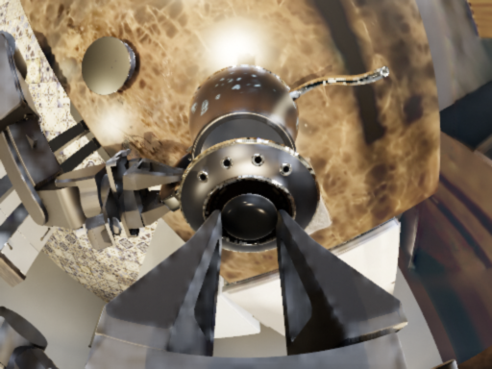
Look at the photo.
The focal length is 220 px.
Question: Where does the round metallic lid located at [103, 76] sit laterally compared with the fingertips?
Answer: Left: 20.8 centimeters.

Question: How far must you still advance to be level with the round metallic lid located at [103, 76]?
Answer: 20.7 centimeters.

